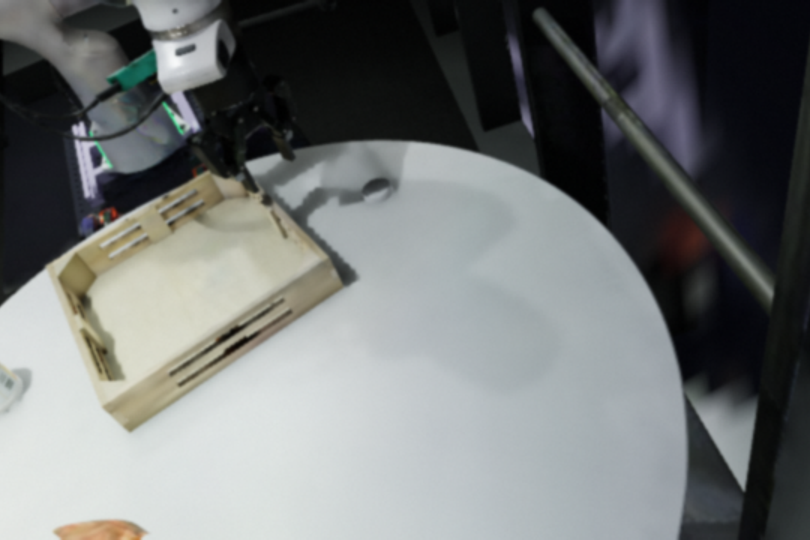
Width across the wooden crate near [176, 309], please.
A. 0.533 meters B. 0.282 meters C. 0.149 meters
B
